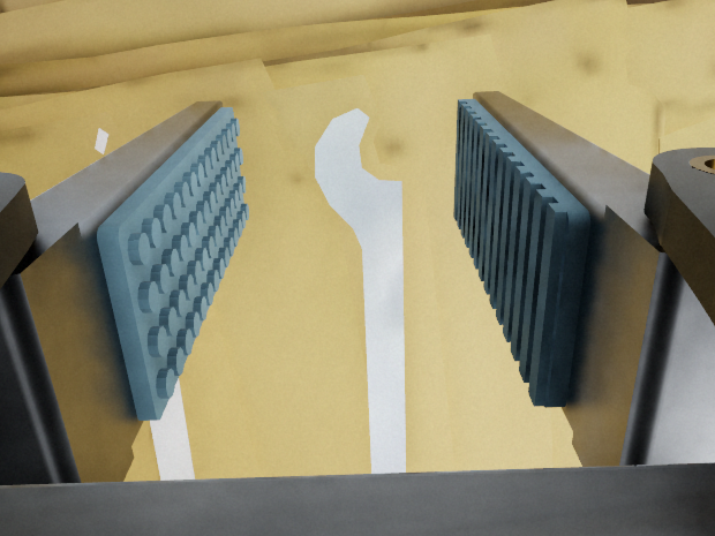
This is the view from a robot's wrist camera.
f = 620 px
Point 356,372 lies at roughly 191 mm from the camera.
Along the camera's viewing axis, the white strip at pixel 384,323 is 182 mm out.
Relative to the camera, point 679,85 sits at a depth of 161 mm.
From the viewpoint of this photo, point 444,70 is 156 mm away.
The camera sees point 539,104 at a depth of 159 mm.
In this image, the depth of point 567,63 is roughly 154 mm.
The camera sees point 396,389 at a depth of 191 mm.
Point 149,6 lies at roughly 160 mm from the camera.
